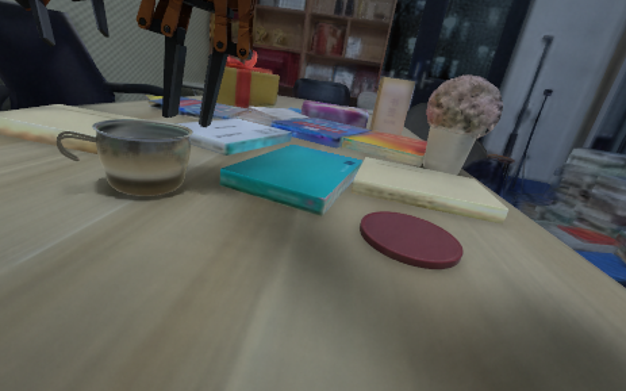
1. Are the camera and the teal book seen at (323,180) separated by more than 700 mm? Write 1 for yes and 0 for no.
0
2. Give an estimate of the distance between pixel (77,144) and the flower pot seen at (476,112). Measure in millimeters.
569 mm
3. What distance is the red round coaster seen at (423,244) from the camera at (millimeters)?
265 mm
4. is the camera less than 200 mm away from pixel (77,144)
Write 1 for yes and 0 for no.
0
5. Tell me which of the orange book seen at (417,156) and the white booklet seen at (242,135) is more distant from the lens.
The orange book
